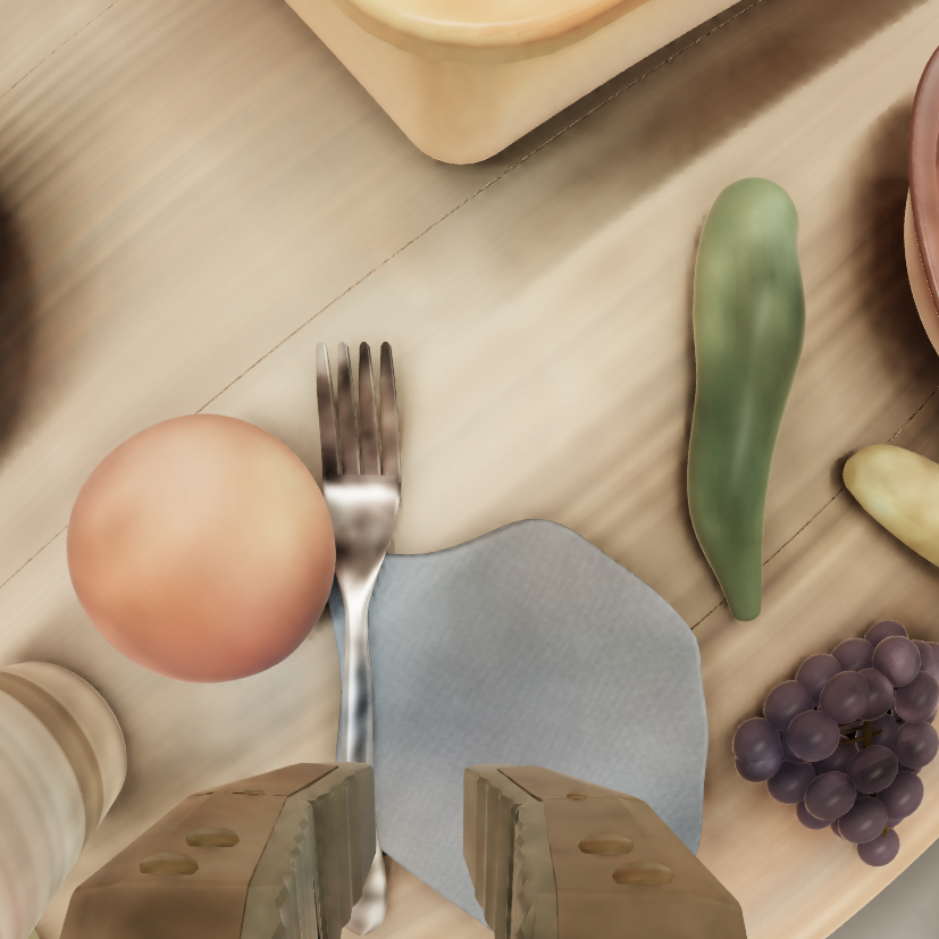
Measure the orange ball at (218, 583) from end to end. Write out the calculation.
Physical size ≈ 6.5 cm
Opposite edges: (141, 430), (262, 671)
Apparent size = √((262 − 141)² + (671 − 430)²) = 270 px
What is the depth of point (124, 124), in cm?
22.8
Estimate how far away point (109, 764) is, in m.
0.20
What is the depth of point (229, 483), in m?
0.16
